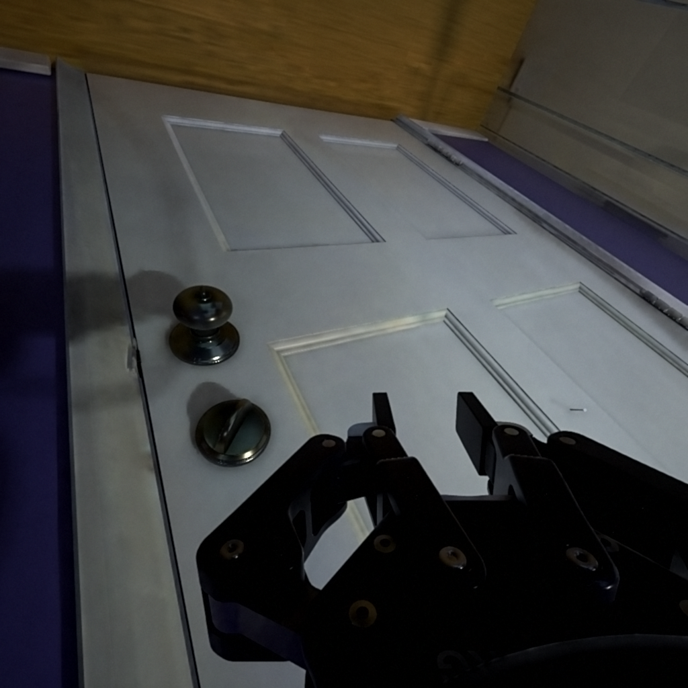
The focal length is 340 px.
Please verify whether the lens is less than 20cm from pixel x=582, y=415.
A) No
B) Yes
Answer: A) No
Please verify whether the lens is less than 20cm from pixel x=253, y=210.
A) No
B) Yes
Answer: A) No
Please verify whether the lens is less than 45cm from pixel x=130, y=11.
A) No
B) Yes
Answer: A) No
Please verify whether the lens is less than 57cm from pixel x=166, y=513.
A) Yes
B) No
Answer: A) Yes
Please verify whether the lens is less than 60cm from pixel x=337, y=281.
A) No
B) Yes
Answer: B) Yes
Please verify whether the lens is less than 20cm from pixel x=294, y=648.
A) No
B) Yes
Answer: B) Yes
